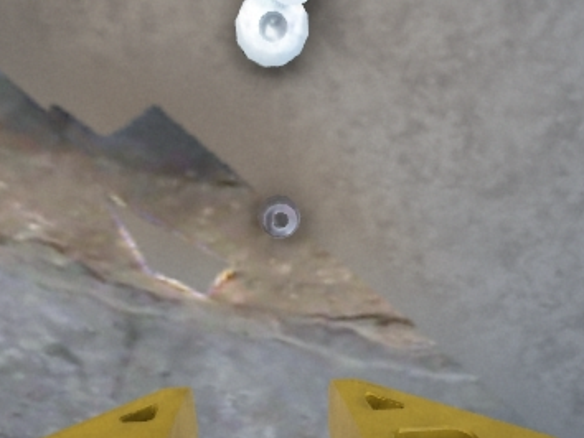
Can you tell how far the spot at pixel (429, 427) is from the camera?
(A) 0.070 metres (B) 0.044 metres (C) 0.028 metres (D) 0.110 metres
(A)
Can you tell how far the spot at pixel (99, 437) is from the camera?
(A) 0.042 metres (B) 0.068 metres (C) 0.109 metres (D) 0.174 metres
(B)
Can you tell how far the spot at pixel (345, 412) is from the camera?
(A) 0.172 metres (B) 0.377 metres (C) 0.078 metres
(C)
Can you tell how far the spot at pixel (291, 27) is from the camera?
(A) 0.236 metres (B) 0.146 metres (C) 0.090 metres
(B)
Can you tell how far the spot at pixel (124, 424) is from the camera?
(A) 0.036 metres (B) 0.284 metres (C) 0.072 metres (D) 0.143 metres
(C)
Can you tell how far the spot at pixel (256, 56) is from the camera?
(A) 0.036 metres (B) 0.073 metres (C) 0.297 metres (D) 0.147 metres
(D)
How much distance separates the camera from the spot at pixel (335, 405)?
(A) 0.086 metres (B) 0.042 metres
(A)
